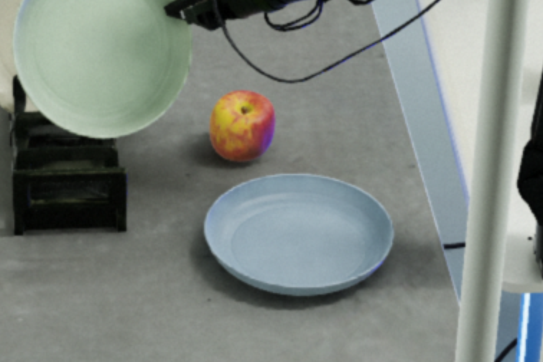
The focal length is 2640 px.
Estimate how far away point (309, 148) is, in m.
2.881
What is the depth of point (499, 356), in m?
3.752
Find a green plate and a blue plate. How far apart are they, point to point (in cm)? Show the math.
Green plate: at (119, 63), depth ≈ 277.0 cm
Blue plate: at (265, 253), depth ≈ 271.7 cm
Offset in the image plane ≈ 24.7 cm
Depth offset = 277.0 - 271.7 = 5.3 cm
Distance = √(offset in the image plane² + depth offset²) = √(24.7² + 5.3²) = 25.3 cm
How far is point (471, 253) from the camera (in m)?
1.384
